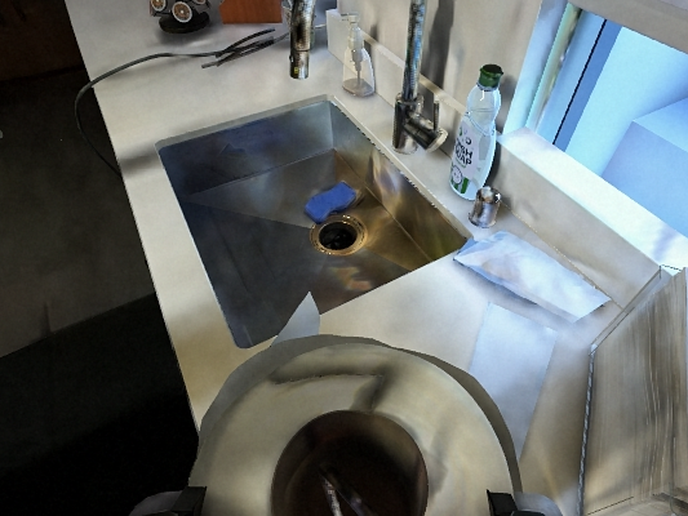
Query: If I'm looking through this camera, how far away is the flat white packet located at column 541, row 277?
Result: around 58.9 cm
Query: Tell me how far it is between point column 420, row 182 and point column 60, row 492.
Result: around 137.1 cm
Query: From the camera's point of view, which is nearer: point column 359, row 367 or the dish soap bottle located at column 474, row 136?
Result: point column 359, row 367
